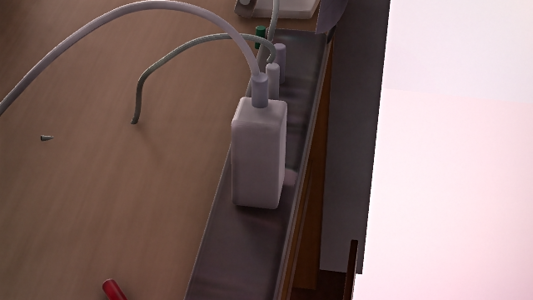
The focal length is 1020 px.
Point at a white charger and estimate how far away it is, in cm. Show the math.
Location: (267, 133)
Endpoints: (255, 207), (261, 72)
Span in pixels = sqrt((261 - 255)^2 + (207 - 72)^2) = 135 px
True span ≈ 7.7 cm
Distance = focal length * true span / span in pixels = 1020 * 7.7 / 135 = 58.2 cm
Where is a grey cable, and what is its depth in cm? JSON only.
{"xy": [177, 50], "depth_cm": 61.3}
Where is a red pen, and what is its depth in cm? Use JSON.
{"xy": [111, 292], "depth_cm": 53.0}
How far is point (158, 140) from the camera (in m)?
0.64
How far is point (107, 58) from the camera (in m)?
0.71
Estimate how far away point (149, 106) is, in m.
0.67
